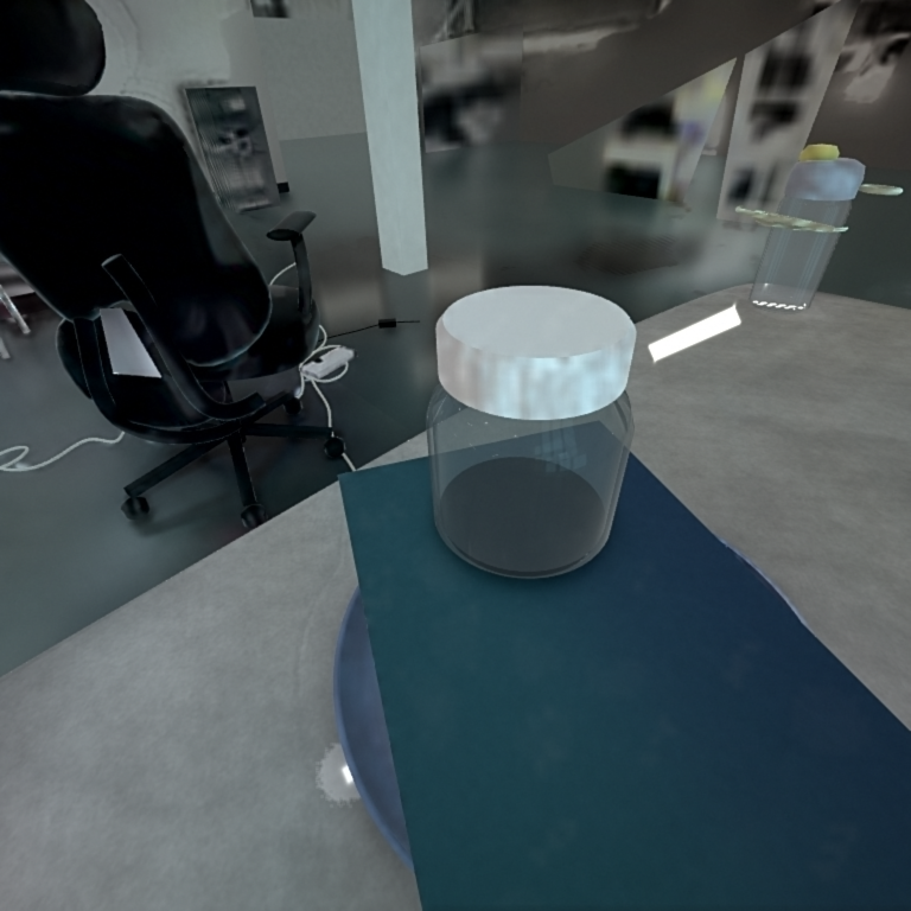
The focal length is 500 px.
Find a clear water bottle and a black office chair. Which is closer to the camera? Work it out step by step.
Clear water bottle: at (808, 243), depth ≈ 62.4 cm
Black office chair: at (132, 199), depth ≈ 96.3 cm
Compare the depths: 62.4 < 96.3
Closer to the camera: clear water bottle
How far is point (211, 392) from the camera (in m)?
1.334
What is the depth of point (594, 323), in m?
0.165
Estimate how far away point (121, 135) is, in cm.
90.6
